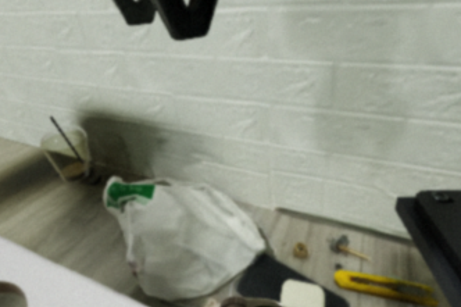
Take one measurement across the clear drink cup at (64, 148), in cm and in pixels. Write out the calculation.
Physical size ≈ 13.4 cm
Edge pixels: (64, 126), (64, 180)
Apparent size = 180 − 126 = 54 px
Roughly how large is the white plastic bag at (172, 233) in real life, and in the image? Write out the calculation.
Physical size ≈ 25.9 cm
Edge pixels: (107, 182), (233, 280)
Apparent size = √((233 − 107)² + (280 − 182)²) = 160 px
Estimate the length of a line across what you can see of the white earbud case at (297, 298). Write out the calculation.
Physical size ≈ 5.8 cm
Edge pixels: (280, 295), (324, 304)
Apparent size = √((324 − 280)² + (304 − 295)²) = 45 px
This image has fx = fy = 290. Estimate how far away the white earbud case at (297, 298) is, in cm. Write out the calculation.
Distance = focal length × physical size / apparent size = 290 × 5.8 / 45 = 37.4 cm
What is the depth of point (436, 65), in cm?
36.8
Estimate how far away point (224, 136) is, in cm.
54.9
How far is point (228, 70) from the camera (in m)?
0.486
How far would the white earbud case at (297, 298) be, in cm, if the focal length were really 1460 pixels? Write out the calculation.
Distance = focal length × physical size / apparent size = 1460 × 5.8 / 45 = 188.2 cm
